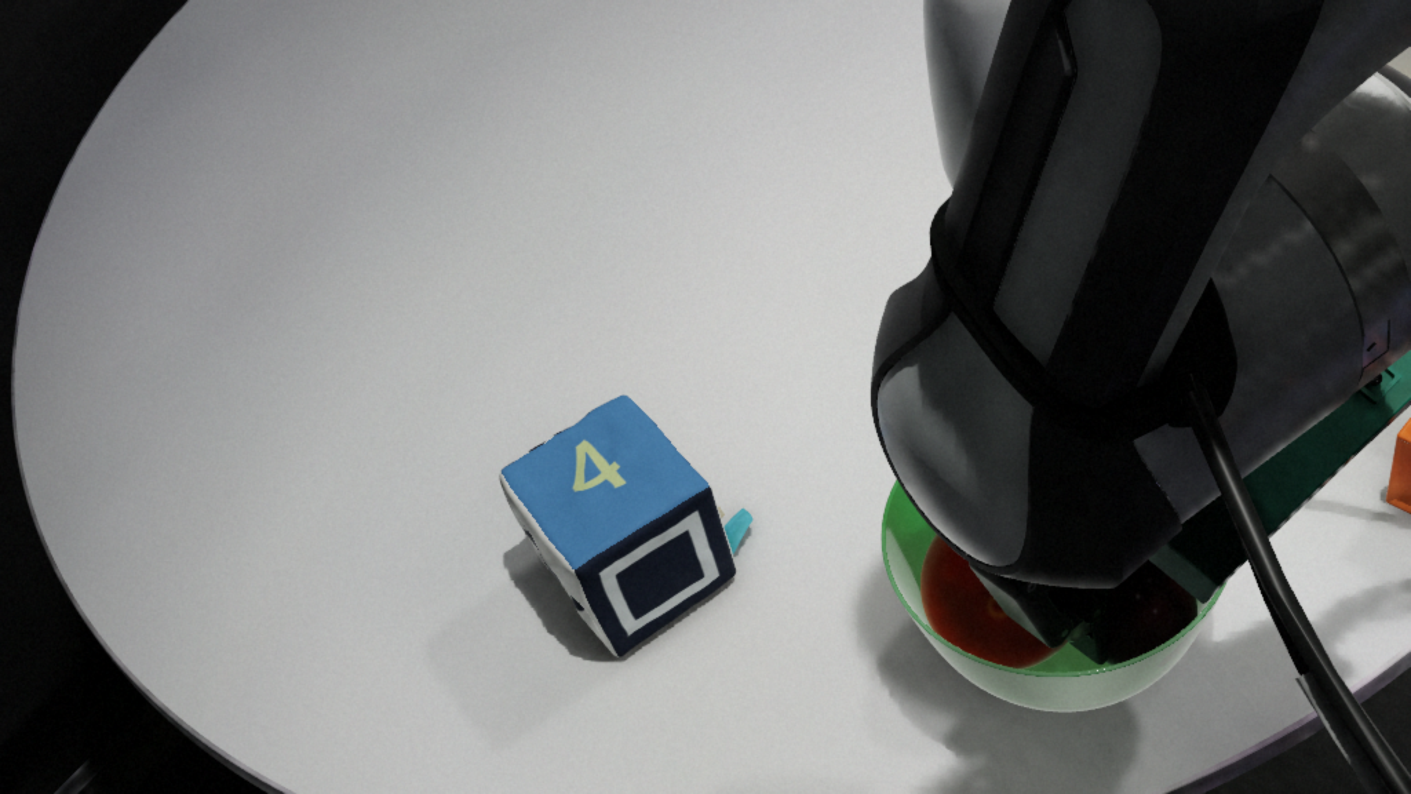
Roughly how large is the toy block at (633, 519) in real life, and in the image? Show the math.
True span ≈ 10.9 cm
Endpoints: (569, 427), (694, 606)
Span in pixels = √((694 − 569)² + (606 − 427)²) = 218 px
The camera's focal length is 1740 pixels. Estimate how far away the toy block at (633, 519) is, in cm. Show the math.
Depth = focal length × true span ÷ span in pixels = 1740 × 10.9 ÷ 218 = 87.0 cm
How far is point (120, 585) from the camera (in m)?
0.960
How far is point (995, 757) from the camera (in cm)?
79.2
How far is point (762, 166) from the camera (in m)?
1.070
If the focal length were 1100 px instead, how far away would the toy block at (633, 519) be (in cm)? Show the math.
Depth = focal length × true span ÷ span in pixels = 1100 × 10.9 ÷ 218 = 55.0 cm
